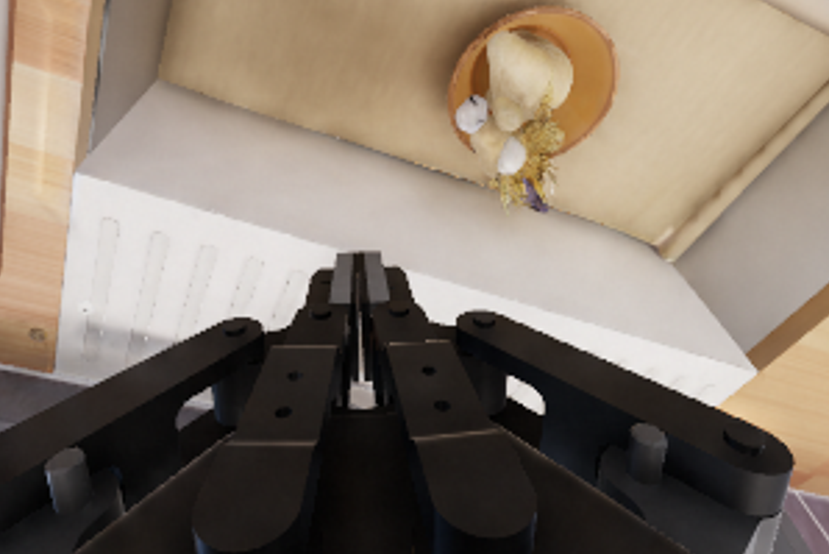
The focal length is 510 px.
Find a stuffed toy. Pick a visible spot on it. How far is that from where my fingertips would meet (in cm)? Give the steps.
Where the fingertips would meet: at (358, 292), depth ≈ 15.3 cm
Stuffed toy: at (502, 143), depth ≈ 23.2 cm
Forward = object depth - fingertip depth = 23.2 - 15.3 = 7.9 cm
Right of the fingertips ≈ 6.2 cm
Down from the fingertips ≈ -5.3 cm
Total distance = √(forward² + right² + down²) = √(7.9² + 6.2² + (-5.3)²) = 11.4 cm
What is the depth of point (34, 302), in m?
0.21
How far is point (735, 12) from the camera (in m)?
0.24
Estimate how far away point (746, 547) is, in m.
0.07
